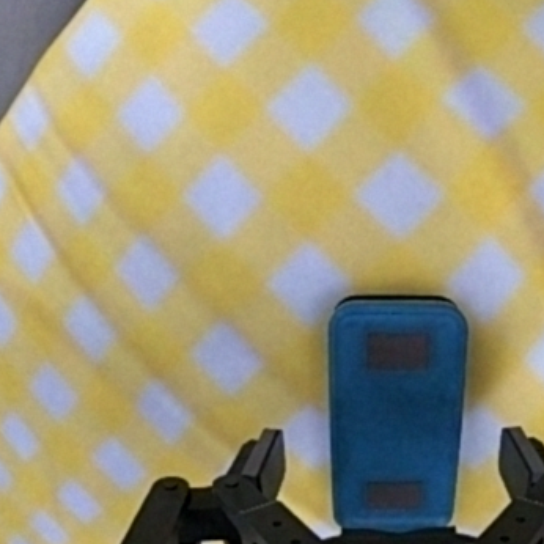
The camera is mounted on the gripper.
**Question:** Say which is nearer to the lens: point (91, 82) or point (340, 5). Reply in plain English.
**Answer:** Pretty sure it's point (340, 5).

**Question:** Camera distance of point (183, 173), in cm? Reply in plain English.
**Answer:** Point (183, 173) sits about 20.7 cm away.

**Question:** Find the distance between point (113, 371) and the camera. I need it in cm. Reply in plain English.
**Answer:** About 23.4 cm from the camera.

